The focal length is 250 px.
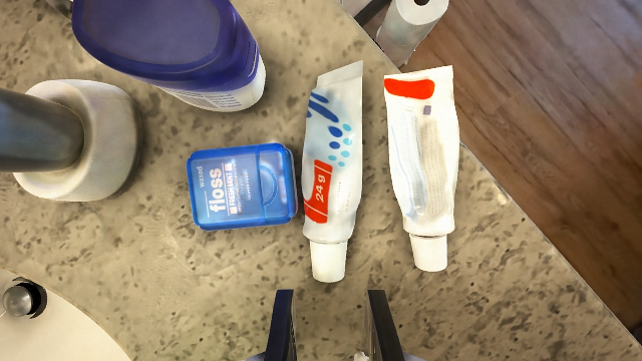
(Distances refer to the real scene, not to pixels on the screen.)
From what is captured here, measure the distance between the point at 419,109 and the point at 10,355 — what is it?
0.51 meters

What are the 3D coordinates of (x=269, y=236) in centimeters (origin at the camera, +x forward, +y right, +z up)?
(14.0, -2.9, -3.1)

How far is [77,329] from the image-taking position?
287 millimetres

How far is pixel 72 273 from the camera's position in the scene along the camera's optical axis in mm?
142

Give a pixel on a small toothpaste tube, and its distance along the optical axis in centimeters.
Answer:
(328, 206), 11.8 centimeters

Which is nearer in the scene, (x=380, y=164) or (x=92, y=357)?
(x=380, y=164)

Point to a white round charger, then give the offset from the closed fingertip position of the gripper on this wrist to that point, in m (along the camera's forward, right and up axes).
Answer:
(116, 146), offset (0.014, -0.103, 0.070)

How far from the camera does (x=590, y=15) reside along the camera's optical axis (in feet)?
3.11

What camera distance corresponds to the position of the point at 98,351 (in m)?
0.28

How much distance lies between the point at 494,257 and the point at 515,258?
1.2cm

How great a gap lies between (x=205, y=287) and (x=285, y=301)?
0.07 meters

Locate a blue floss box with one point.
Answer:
(244, 184)

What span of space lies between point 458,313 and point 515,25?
123.9 centimetres

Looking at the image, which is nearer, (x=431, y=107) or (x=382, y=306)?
(x=382, y=306)

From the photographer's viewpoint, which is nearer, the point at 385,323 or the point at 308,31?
the point at 385,323

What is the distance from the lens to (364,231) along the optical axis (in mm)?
139

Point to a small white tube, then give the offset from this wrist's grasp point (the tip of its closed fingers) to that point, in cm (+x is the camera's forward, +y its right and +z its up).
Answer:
(424, 94), offset (2.1, 4.9, 9.7)

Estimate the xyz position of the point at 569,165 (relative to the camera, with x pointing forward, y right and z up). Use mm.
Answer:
(979, 970, 57)

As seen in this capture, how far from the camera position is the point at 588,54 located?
0.95 metres

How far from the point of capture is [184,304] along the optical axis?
142mm

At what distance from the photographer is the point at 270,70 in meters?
0.14
